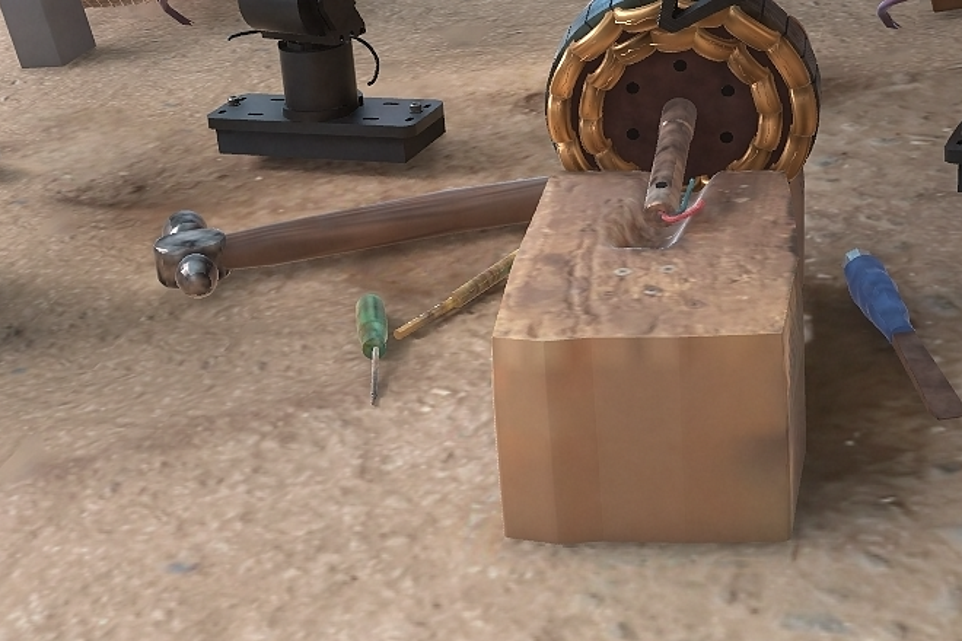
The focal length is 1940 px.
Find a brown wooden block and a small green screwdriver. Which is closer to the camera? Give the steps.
Brown wooden block: pixel (623, 418), depth ~ 100.4 cm
Small green screwdriver: pixel (366, 305), depth ~ 132.7 cm
Compare the depths: 100.4 < 132.7
Answer: brown wooden block
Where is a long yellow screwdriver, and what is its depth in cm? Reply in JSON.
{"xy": [505, 267], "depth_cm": 137.8}
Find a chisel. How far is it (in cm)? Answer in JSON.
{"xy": [926, 376], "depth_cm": 114.8}
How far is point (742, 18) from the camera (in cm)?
112.6
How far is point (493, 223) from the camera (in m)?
1.466
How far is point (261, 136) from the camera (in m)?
1.652
